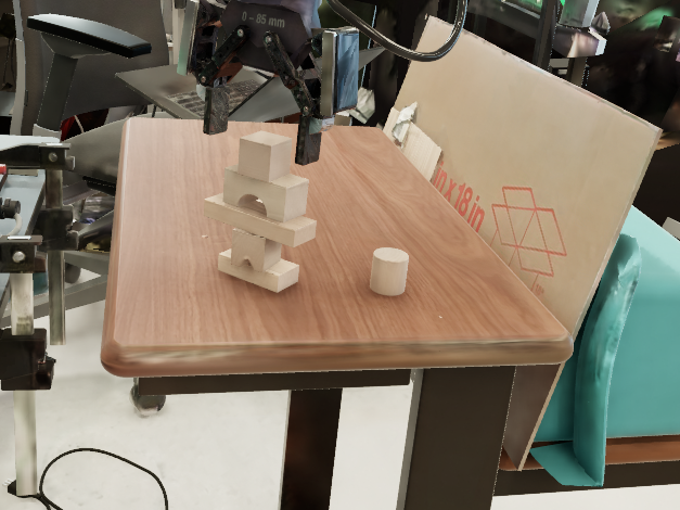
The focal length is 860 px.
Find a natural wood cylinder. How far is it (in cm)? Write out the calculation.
Location: (392, 284)
Opposite edges: (385, 294), (392, 248)
Size in pixels = sqrt((392 - 385)^2 + (294 - 248)^2) = 47 px
Real size: about 3.8 cm
Depth = focal length * real size / size in pixels = 860 * 3.8 / 47 = 69.5 cm
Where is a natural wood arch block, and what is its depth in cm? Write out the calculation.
Location: (291, 194)
Opposite edges: (223, 186), (306, 201)
Size in pixels = sqrt((306 - 223)^2 + (201 - 186)^2) = 84 px
Real size: about 6.8 cm
Depth = focal length * real size / size in pixels = 860 * 6.8 / 84 = 69.6 cm
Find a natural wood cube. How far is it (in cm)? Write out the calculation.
Location: (255, 163)
Opposite edges: (238, 154), (290, 158)
Size in pixels = sqrt((290 - 238)^2 + (158 - 154)^2) = 52 px
Real size: about 4.0 cm
Depth = focal length * real size / size in pixels = 860 * 4.0 / 52 = 66.2 cm
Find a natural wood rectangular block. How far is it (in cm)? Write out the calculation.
Location: (280, 273)
Opposite edges: (218, 263), (298, 279)
Size in pixels = sqrt((298 - 218)^2 + (279 - 263)^2) = 82 px
Real size: about 6.6 cm
Depth = focal length * real size / size in pixels = 860 * 6.6 / 82 = 69.2 cm
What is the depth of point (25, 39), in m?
1.71
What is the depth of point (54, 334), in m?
1.01
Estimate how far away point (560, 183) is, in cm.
76.3
